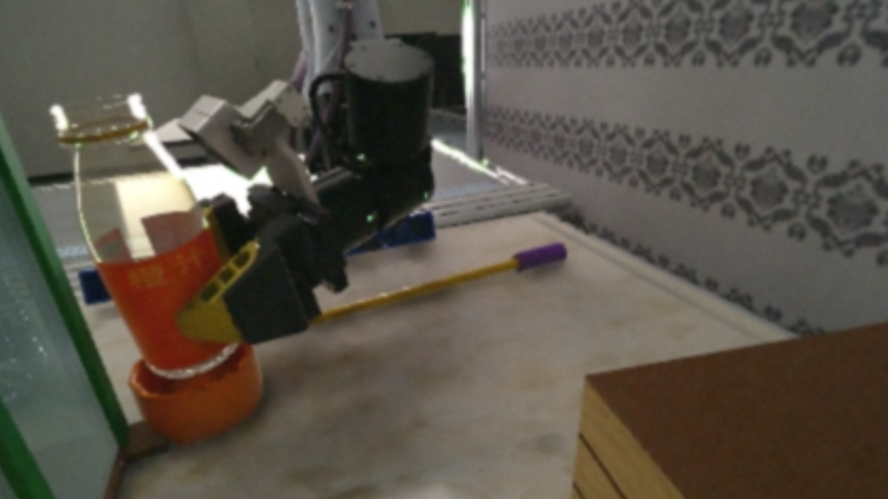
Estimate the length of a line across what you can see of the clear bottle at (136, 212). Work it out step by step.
Real size ≈ 15.7 cm
Endpoints: (84, 99), (209, 369)
Size in pixels = sqrt((209 - 84)^2 + (369 - 99)^2) = 298 px
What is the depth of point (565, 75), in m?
0.603
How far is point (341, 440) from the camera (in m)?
0.253
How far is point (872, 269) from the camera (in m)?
0.319
